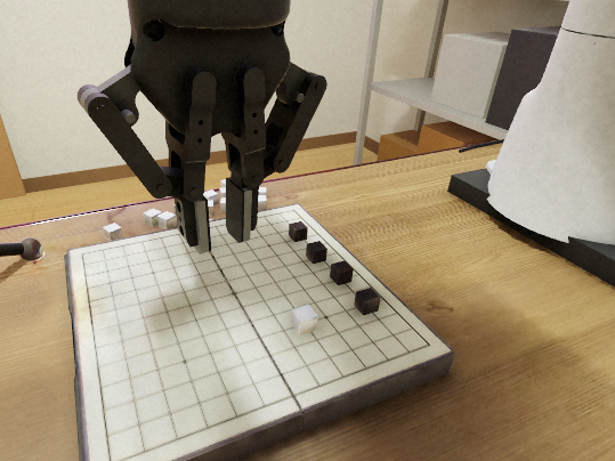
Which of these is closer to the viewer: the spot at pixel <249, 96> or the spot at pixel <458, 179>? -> spot at pixel <249, 96>
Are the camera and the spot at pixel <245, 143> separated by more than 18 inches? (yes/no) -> No
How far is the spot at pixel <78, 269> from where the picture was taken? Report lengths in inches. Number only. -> 10.9
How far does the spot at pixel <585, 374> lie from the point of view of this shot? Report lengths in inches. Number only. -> 9.9
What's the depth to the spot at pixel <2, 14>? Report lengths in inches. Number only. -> 64.5
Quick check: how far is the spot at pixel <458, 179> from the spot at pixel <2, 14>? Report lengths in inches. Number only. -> 78.4
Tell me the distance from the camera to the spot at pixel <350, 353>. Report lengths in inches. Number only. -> 9.1
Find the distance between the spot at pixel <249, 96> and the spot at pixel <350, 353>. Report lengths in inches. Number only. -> 5.7
